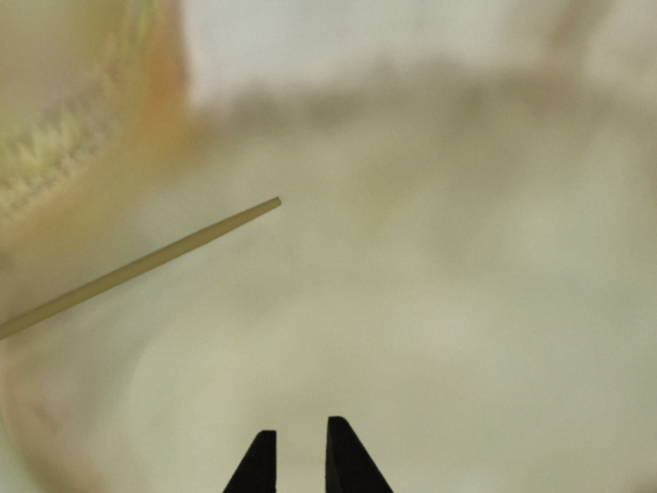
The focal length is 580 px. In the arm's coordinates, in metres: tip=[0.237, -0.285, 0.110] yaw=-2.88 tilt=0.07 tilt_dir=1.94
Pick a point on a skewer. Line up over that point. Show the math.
Skewer: pixel (8, 325)
Going straight down, the gripper lands at: (301, 291)
Gap right in the picture ≈ -0.071 m
Gap up in the picture ≈ -0.003 m
Picture right, in the arm's axes = (cos(yaw), sin(yaw)) = (cos(-2.88), sin(-2.88)) = (-0.966, -0.259)
Picture up, in the arm's axes = (-sin(yaw), cos(yaw)) = (0.259, -0.966)
Move = gap right * picture right + gap up * picture up = -0.071 * (-0.966, -0.259) + (-0.003) * (0.259, -0.966) = (0.068, 0.021) m
New position = tip + move = (0.237, -0.285) + (0.068, 0.021) = (0.305, -0.264) m
Distance to move = sqrt(0.068^2 + 0.021^2) = 0.071 m
Lined up already (within 0.02 m)? 0.071 >= 0.02, so no
